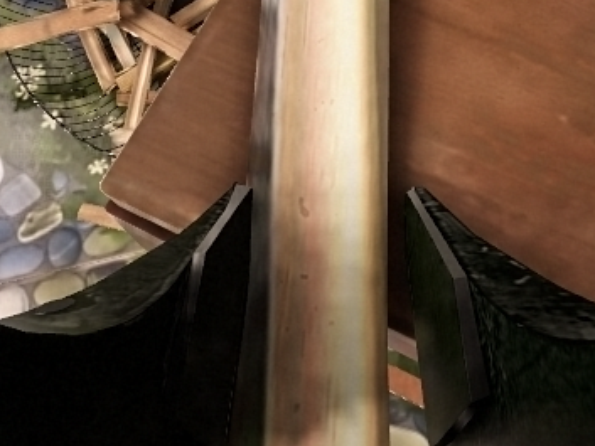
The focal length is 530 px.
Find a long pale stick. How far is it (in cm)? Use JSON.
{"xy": [321, 295], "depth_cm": 14.5}
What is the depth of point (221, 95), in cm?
16.8
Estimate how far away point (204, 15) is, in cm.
56.3
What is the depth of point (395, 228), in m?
0.155
